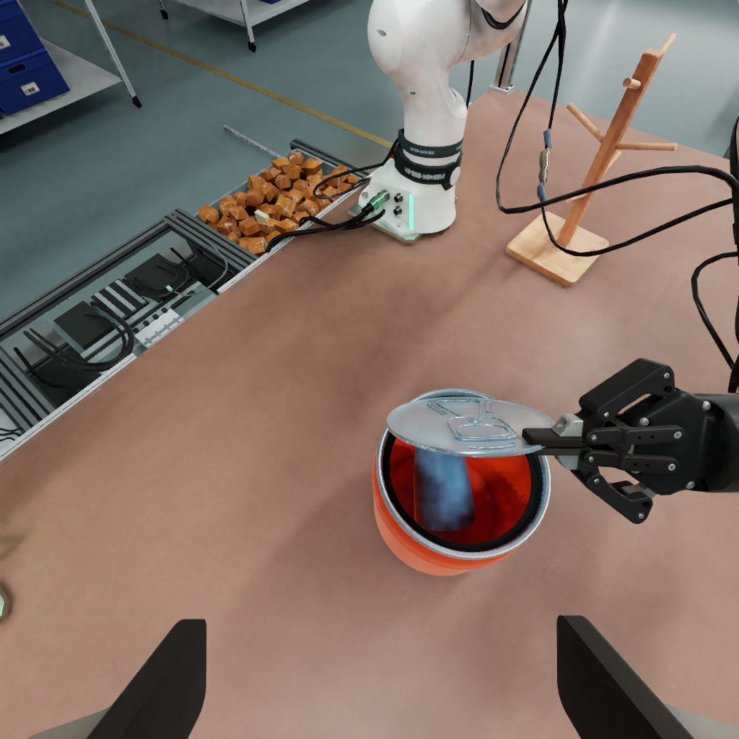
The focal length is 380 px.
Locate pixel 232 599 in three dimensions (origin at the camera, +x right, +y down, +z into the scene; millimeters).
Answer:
(-178, 299, 500)

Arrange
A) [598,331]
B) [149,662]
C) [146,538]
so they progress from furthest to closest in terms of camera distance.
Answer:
[598,331] → [146,538] → [149,662]

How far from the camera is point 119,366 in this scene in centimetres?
69.2

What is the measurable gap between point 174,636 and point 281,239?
2.787 ft

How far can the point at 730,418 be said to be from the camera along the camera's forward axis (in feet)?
0.871

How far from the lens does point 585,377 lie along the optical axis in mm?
659

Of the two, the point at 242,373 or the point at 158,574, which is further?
the point at 242,373

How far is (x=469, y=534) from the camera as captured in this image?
1.704ft

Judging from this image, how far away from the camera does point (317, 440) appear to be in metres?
0.609

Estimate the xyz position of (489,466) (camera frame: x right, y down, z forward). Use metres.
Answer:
(0.166, 0.134, 0.530)

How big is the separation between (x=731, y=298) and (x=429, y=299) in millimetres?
583

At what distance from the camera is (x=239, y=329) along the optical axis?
724mm

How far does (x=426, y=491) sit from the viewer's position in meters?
0.472

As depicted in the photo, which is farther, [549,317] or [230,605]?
[549,317]

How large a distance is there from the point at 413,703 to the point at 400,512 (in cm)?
26.4

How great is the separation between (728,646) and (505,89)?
1371 mm

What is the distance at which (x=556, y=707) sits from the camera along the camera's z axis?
0.440 m

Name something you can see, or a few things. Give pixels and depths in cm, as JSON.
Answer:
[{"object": "wooden mug tree", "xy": [627, 101], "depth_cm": 56.7}]
